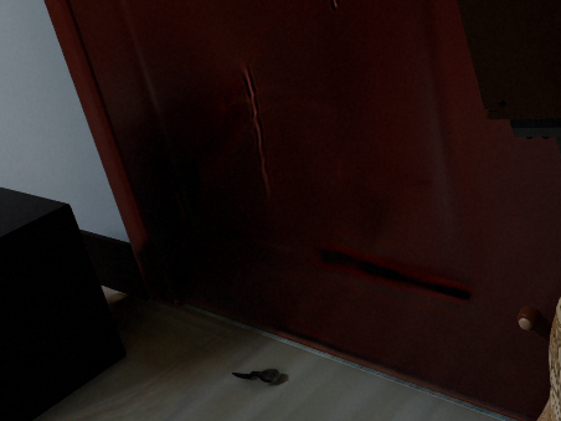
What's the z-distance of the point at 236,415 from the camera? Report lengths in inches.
44 inches
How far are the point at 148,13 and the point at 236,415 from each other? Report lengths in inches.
24 inches
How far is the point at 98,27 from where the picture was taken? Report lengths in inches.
47 inches
